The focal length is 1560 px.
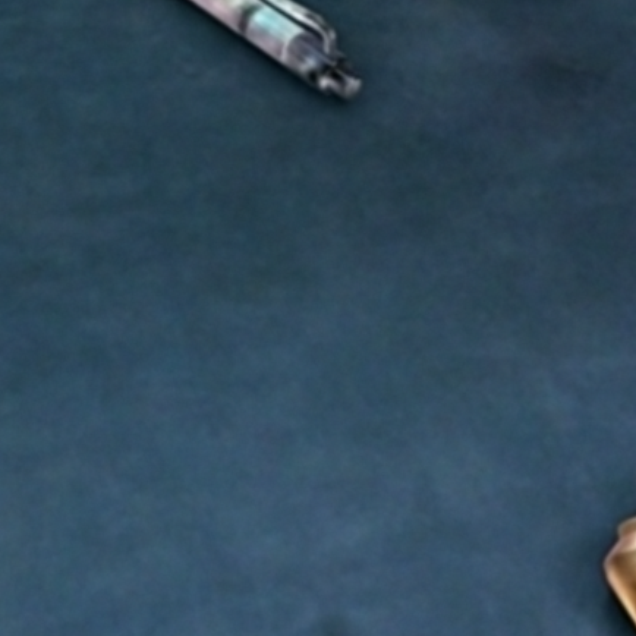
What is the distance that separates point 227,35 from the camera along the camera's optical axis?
0.39 meters

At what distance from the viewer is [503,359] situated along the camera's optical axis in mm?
330

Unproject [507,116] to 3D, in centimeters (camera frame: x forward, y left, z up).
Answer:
(37.7, -4.6, 4.9)

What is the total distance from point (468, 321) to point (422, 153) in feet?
0.17

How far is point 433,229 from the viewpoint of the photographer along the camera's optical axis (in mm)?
352

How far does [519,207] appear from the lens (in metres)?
0.36

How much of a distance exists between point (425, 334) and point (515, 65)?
0.09 meters

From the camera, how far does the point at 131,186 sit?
354mm

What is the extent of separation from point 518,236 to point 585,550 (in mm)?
80

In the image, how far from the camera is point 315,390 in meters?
0.32

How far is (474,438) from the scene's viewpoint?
1.040 ft

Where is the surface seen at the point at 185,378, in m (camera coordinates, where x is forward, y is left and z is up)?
(0.321, 0.027, -0.012)

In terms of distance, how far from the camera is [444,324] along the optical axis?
1.099 ft

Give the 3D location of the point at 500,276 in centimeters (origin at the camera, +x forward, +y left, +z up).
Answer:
(34.5, -4.0, 0.9)

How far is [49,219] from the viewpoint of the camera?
13.62 inches

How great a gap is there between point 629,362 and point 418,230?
0.06 m
